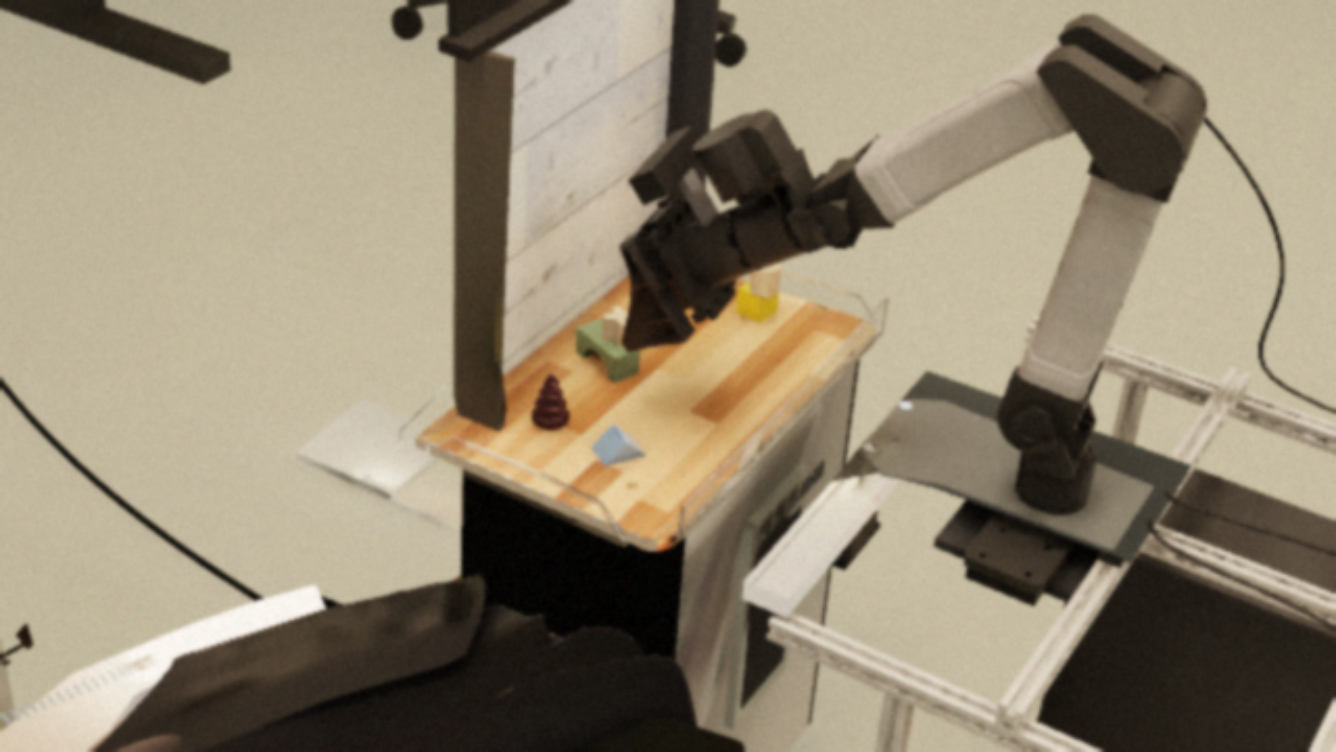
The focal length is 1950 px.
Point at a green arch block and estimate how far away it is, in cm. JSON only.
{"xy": [618, 368], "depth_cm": 177.2}
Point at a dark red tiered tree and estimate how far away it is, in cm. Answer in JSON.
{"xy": [550, 397], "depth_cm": 170.1}
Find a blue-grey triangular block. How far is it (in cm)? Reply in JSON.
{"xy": [612, 441], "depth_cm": 168.6}
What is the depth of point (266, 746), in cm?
142.0
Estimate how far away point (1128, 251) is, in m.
1.464
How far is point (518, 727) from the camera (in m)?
1.460
